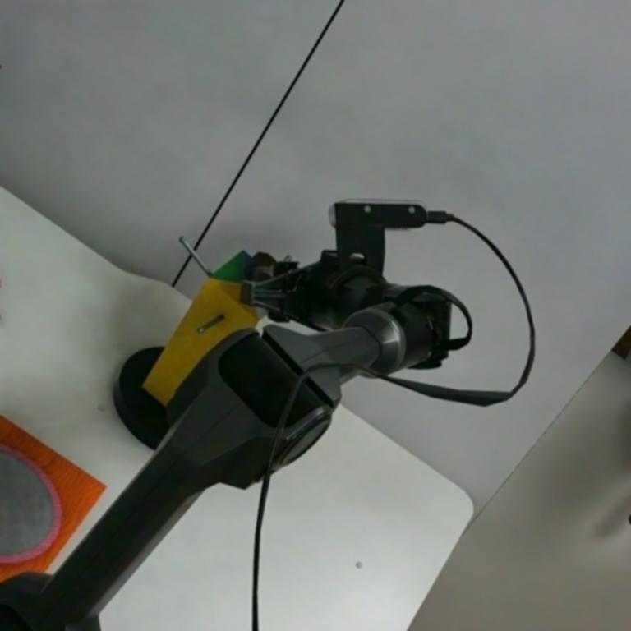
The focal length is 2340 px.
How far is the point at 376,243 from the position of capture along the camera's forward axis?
6.770 feet

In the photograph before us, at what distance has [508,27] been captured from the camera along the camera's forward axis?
213.3 cm

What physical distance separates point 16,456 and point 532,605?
0.64 m

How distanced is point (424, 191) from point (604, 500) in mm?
379

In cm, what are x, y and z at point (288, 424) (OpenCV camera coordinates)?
(-2.0, 8.0, 173.1)

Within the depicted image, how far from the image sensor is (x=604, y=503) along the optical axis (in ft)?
7.82

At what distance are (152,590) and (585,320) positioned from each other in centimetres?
49.2

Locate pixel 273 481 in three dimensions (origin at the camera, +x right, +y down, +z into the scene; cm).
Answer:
(-4.2, 16.6, 233.4)

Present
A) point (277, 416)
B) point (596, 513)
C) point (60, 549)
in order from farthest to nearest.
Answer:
point (596, 513)
point (60, 549)
point (277, 416)

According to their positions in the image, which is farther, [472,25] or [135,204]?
[135,204]

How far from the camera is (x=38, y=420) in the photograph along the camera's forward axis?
2.25 m

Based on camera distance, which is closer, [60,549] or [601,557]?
[60,549]

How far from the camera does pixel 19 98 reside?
240.2cm

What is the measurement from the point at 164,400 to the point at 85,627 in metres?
0.52

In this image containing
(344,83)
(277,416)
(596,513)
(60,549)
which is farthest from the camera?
(596,513)

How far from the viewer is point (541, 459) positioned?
238.6cm

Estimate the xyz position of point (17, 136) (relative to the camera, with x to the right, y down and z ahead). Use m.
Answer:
(-0.309, -0.185, 2.431)

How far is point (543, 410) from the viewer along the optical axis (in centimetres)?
235.0

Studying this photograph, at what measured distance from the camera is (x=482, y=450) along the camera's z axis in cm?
240.9

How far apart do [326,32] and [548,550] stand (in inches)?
23.97

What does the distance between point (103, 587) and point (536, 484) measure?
2.427 feet

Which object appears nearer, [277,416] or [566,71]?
[277,416]

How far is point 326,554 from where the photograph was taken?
2.30 metres
